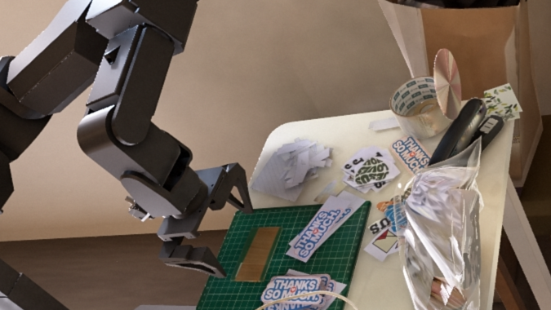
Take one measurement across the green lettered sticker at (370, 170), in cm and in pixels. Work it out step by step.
Real size: about 6.8 cm
Opposite edges: (349, 176), (394, 164)
Size in the image = sqrt((394 - 349)^2 + (176 - 164)^2) = 47 px
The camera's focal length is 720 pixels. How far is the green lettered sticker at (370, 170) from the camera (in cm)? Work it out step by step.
Distance from the camera = focal length * real size / size in the image = 720 * 6.8 / 47 = 104.2 cm
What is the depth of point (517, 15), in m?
1.057
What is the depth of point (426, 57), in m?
1.148
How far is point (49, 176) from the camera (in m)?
2.188
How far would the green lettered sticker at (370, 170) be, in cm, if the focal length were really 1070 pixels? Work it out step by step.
Distance from the camera = focal length * real size / size in the image = 1070 * 6.8 / 47 = 154.8 cm
